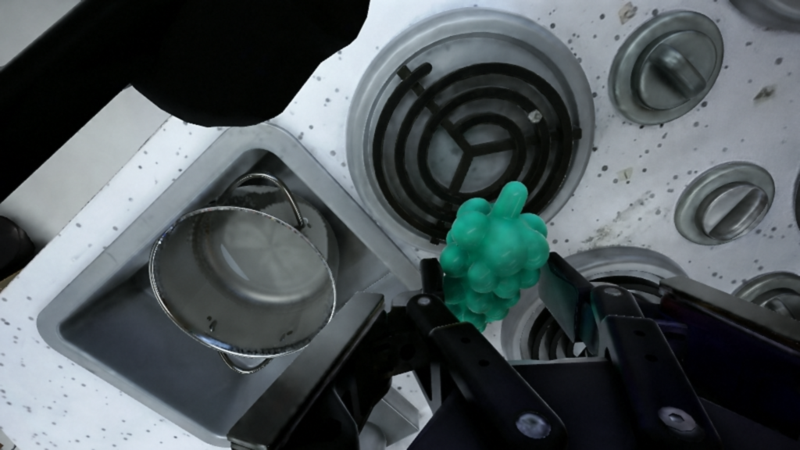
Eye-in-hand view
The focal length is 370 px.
Move the end effector until it points at the hob knob @ (740, 211) — how far in each direction, sideways and vertical? Answer in a sentence.
It needs 151 millimetres right and 15 millimetres up.
The silver pot @ (208, 309), left of the hand or right of it? Answer in a sentence.
I'd say left.
Is the hob knob @ (740, 211) beyond where the jaws end up after a 34 millimetres advance along their pointing direction?
yes
How far into the scene is the silver pot @ (208, 309), counting from the camera? Tell me briefly.
Estimated at 297 millimetres.
